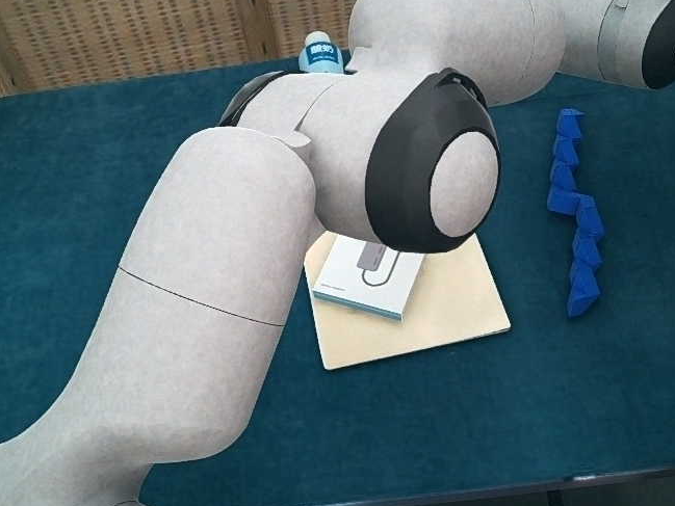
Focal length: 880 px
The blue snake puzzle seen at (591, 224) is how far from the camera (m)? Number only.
1.038
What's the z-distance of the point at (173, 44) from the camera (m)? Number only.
1.744
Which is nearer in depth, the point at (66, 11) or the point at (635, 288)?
point at (635, 288)
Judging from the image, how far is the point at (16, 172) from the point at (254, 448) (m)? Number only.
0.576
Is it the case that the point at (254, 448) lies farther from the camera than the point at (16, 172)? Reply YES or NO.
NO
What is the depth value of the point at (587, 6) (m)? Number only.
0.837
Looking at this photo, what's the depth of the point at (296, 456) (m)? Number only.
0.948
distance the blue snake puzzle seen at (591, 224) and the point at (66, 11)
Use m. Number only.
1.095
